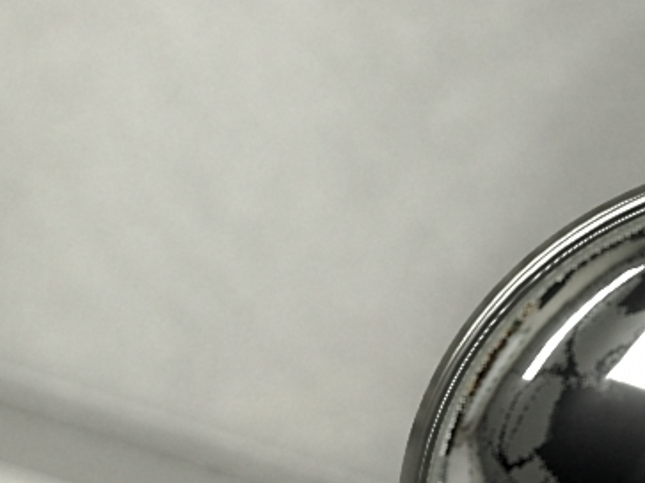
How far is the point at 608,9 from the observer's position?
0.883ft

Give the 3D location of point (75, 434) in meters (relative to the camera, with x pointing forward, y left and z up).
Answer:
(0.295, 0.047, -0.037)

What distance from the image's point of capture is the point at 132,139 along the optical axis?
0.941ft

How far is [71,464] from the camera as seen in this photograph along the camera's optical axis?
11.27 inches

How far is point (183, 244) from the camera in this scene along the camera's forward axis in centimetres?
29.1

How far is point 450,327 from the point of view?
0.946 ft

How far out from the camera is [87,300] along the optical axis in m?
0.296

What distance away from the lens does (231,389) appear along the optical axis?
29.7 cm

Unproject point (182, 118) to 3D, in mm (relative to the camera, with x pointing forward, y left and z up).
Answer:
(284, 26, 23)

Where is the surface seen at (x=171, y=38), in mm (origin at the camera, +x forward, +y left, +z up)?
(281, 28, 38)

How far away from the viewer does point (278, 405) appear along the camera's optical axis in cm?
29.7

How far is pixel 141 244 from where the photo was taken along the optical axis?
29.2 centimetres
